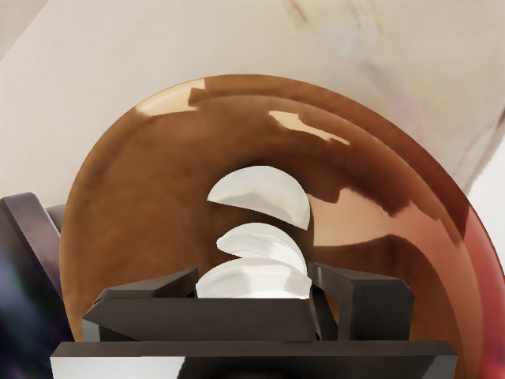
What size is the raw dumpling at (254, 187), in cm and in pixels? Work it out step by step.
True size: about 5.7 cm
Endpoints: (222, 178), (309, 204)
Size in pixels = sqrt((309 - 222)^2 + (204 - 178)^2) = 91 px
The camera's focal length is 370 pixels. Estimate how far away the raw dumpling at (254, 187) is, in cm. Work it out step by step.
Distance = focal length * true size / size in pixels = 370 * 5.7 / 91 = 23.2 cm
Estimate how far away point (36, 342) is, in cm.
23.0
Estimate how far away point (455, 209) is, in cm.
12.2
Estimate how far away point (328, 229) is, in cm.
23.2
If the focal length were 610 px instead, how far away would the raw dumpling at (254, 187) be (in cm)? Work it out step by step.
Distance = focal length * true size / size in pixels = 610 * 5.7 / 91 = 38.2 cm
